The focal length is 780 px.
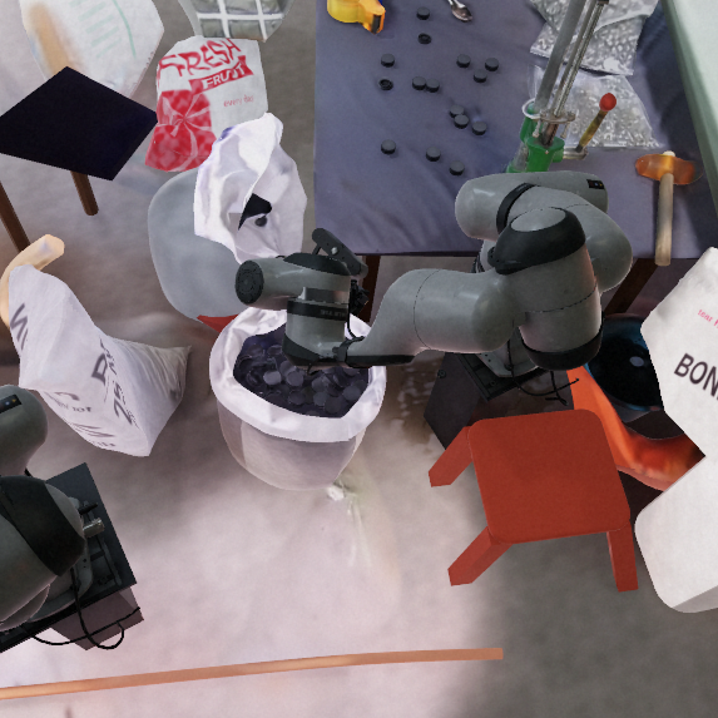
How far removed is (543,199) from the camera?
1.163 metres

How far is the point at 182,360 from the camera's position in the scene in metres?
2.016

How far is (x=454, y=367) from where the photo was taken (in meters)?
1.730

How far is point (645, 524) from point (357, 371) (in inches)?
31.24

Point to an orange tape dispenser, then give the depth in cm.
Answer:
(342,6), 197.8 cm

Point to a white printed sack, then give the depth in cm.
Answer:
(137, 396), 174.2 cm

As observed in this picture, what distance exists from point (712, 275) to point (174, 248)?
1.170m

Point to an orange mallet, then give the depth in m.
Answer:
(684, 172), 1.787 m

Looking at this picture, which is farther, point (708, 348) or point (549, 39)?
point (549, 39)

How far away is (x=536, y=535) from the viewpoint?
157.7cm

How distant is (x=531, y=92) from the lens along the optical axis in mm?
1908

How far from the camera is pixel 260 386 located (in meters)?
1.621

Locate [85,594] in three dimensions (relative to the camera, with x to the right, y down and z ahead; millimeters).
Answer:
(-450, 388, 1296)

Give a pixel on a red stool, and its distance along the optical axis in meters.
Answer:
[567,473], 1.645 meters

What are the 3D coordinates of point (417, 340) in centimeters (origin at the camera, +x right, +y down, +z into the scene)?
(7.9, -2.5, 105.6)

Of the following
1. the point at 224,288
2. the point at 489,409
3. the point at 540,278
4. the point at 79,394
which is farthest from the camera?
the point at 224,288

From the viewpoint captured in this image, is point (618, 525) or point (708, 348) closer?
point (708, 348)

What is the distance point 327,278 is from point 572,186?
16.69 inches

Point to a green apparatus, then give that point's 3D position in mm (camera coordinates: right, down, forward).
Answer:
[541,135], at (367, -448, 1566)

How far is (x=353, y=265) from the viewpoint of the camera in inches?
53.11

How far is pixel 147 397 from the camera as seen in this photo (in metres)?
1.812

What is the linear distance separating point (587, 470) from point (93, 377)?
100.6 cm
